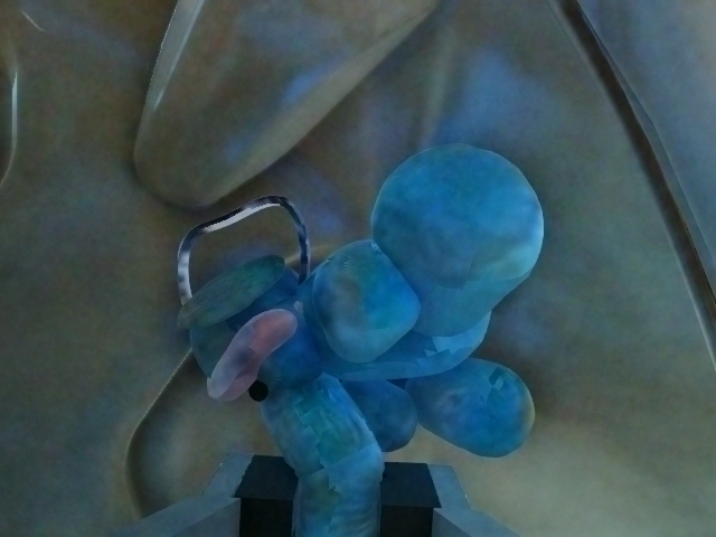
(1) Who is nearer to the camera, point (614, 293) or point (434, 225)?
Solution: point (434, 225)
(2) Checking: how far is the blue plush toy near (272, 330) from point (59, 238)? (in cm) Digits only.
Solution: 4.6
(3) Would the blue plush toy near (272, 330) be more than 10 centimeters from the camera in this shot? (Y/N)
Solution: N.
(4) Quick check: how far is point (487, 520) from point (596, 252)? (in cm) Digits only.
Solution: 4.7
